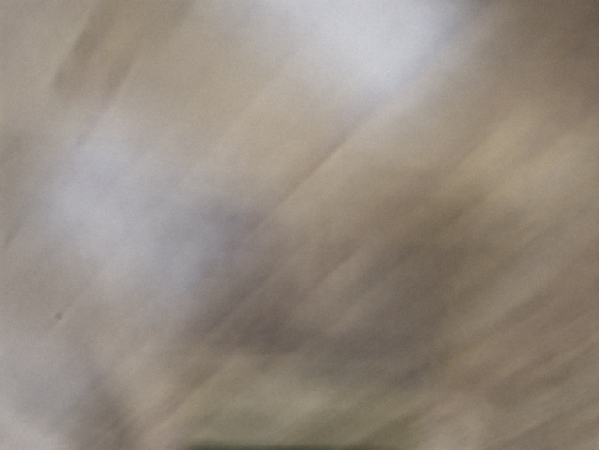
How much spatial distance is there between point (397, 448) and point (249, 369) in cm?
4.1

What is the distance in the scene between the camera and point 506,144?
99 millimetres

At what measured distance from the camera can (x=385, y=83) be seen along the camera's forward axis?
9.4cm

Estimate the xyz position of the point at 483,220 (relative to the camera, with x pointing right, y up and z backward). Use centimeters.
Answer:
(3.1, 0.1, -10.8)

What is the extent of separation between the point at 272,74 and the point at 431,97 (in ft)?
0.08

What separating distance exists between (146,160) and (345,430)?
0.253 feet

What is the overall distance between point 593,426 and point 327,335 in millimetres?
64

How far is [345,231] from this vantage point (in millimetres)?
110

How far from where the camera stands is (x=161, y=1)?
0.09 m

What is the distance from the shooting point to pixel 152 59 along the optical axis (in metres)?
0.09

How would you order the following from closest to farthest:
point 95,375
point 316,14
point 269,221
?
1. point 316,14
2. point 269,221
3. point 95,375

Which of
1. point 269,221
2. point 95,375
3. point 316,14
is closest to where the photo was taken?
point 316,14

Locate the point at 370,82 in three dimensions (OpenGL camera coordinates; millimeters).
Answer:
(10, 21, -94)

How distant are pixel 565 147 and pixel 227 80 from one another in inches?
2.07

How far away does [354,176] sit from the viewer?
0.341 feet

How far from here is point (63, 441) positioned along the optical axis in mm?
149

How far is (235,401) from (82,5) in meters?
0.09

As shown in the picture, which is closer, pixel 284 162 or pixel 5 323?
pixel 284 162

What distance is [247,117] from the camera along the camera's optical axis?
0.322ft

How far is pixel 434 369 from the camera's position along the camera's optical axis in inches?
5.13

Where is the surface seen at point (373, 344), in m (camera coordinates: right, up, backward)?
(0.015, -0.024, -0.127)

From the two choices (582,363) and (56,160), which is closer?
(56,160)

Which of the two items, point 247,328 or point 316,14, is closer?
point 316,14
